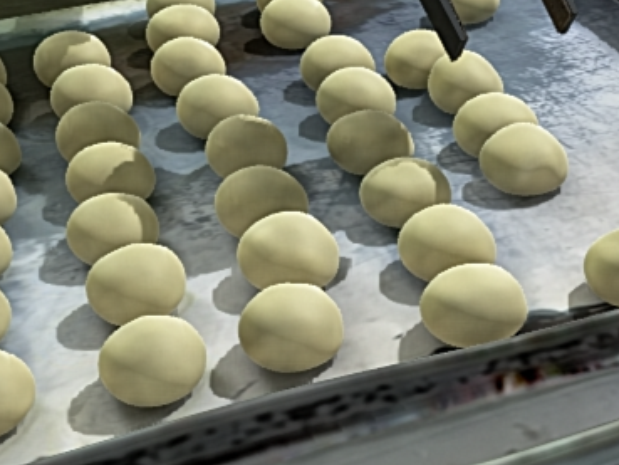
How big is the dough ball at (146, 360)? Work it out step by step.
Physical size ≈ 5.6 cm
Edge pixels: (98, 360), (205, 360)
Apparent size = 205 − 98 = 107 px
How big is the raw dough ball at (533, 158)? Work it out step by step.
Physical size ≈ 5.9 cm
Edge pixels: (480, 158), (566, 158)
Apparent size = 566 − 480 = 86 px
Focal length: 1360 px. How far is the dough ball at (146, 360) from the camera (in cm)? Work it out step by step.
Distance = focal length × physical size / apparent size = 1360 × 5.6 / 107 = 71.2 cm
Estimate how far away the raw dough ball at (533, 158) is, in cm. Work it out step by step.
Distance = focal length × physical size / apparent size = 1360 × 5.9 / 86 = 93.3 cm
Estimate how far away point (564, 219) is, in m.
0.892
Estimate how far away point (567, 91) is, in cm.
106.6
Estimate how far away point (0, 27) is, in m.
1.216
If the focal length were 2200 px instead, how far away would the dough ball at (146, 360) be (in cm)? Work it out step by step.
Distance = focal length × physical size / apparent size = 2200 × 5.6 / 107 = 115.1 cm
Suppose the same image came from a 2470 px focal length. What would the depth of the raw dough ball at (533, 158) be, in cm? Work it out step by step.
Distance = focal length × physical size / apparent size = 2470 × 5.9 / 86 = 169.5 cm
